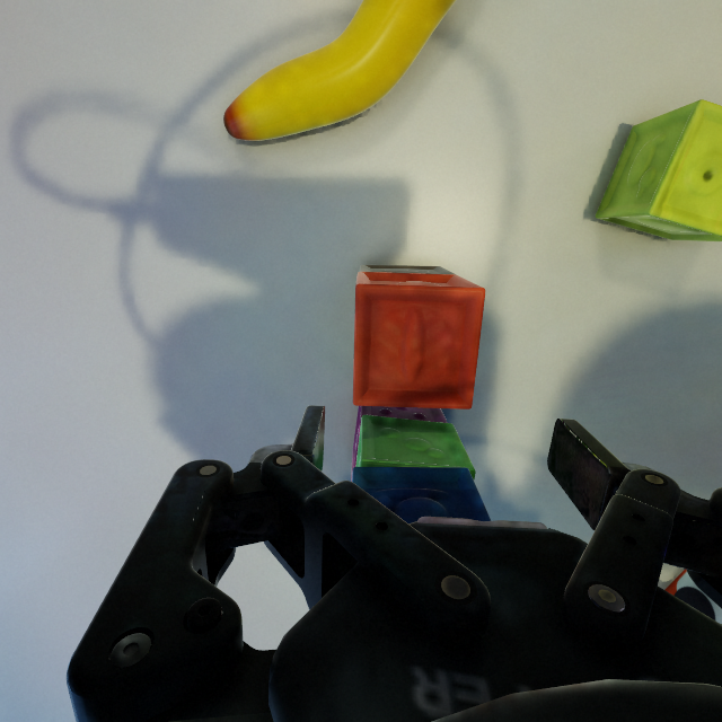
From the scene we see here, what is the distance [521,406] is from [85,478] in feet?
1.094

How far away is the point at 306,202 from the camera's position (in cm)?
26.2

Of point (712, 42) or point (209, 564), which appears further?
point (712, 42)

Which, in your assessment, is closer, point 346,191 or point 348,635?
point 348,635

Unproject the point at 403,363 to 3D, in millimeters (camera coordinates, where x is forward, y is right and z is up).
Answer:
(181, 18, -1)

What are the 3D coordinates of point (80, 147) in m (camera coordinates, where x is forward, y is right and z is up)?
(0.253, -0.170, 0.129)

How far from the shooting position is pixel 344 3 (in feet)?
0.759

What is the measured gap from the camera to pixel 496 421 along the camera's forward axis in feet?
1.001

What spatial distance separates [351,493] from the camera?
9.2 cm

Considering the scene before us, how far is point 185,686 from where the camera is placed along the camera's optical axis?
6.2 centimetres

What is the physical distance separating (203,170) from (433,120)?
0.142 meters

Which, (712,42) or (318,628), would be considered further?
(712,42)

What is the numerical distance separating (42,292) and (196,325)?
0.103 metres

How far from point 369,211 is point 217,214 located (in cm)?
9.6

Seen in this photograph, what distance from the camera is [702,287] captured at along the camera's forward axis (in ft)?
0.904

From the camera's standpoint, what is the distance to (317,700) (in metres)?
0.058

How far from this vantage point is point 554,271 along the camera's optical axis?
0.897ft
